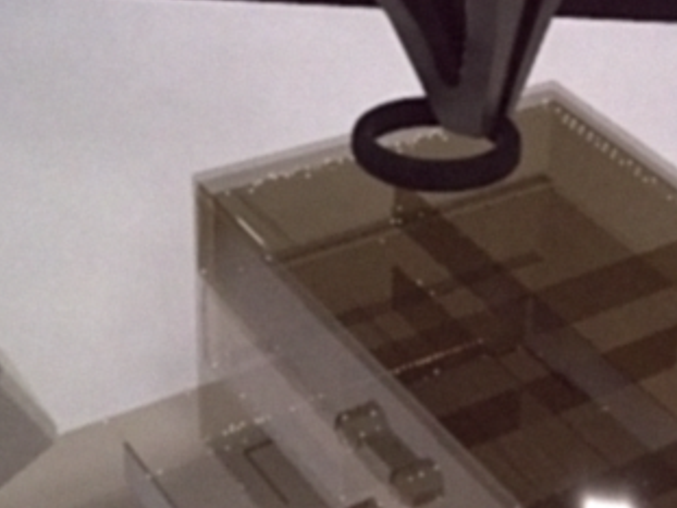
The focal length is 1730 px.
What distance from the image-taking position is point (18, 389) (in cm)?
33.3

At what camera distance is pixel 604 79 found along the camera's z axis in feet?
2.553

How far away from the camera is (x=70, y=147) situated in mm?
720

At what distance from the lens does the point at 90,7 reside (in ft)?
2.704

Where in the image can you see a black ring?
(460, 168)

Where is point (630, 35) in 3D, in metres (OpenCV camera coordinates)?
(0.138, -0.103, 0.814)

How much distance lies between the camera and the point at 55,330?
2.027 feet

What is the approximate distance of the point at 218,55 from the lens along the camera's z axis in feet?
2.586

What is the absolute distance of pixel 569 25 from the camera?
822 mm

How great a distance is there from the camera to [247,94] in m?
0.759
